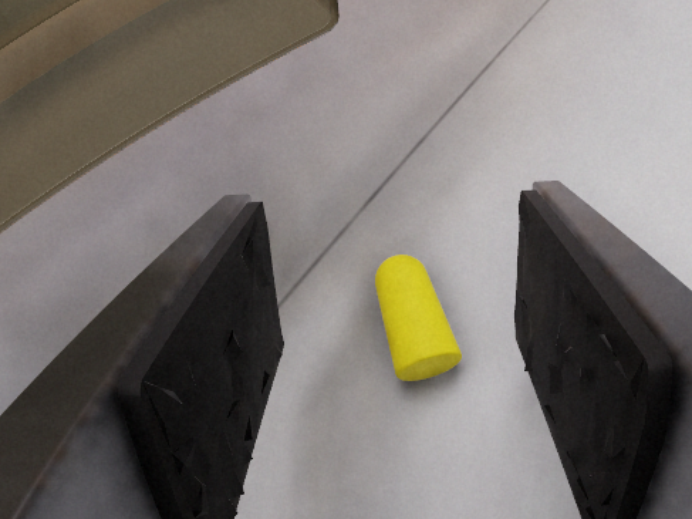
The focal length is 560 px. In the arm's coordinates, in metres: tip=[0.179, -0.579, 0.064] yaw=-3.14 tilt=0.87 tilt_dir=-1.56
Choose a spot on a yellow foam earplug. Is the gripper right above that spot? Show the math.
Yellow foam earplug: pixel (409, 299)
Where the gripper would land: (400, 326)
Offset right in the picture: about 0.002 m
Offset up in the picture: about 0.005 m
Picture right, in the arm's axes = (cos(yaw), sin(yaw)) = (cos(-3.14), sin(-3.14)) = (-1.000, -0.002)
Picture up, in the arm's axes = (-sin(yaw), cos(yaw)) = (0.002, -1.000)
Move = offset right * picture right + offset up * picture up = 0.002 * (-1.000, -0.002) + 0.005 * (0.002, -1.000) = (-0.002, -0.005) m
New position = tip + move = (0.179, -0.579) + (-0.002, -0.005) = (0.177, -0.584) m
Distance to move = sqrt((-0.002)^2 + (-0.005)^2) = 0.005 m
Lined up (within 0.02 m)? 0.005 < 0.02, so yes
